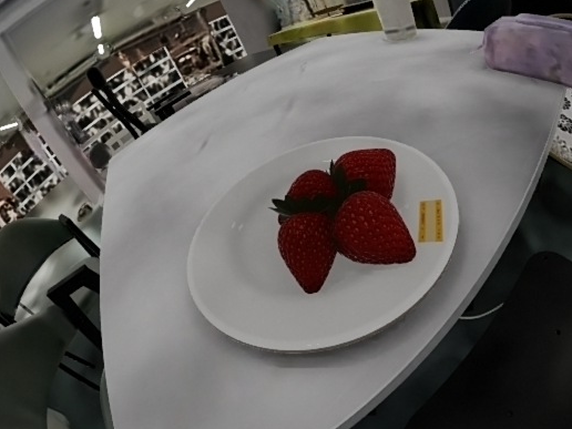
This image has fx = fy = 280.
Query: Which is the more distant of the grey chair at [9, 367] and the gold chair at [567, 163]?
Result: gold chair
Query: Looking at this photo, what's the depth of the strawberry at [302, 242] (centimeters)? No need to be exact. Digits only.
Result: 12
Query: Is the spot at [407, 264] nearer the camera than the spot at [38, 230], or is it the reverse?
Result: spot at [407, 264]
Query: What's the distance to the spot at [452, 196] from the camera position (centimeters)? No need to be exact. Digits only.
Result: 12
Query: Determine whether the spot at [67, 306] is positioned farther from the camera than the spot at [2, 277]. Write 1 for yes and 0 for no.
Result: 0
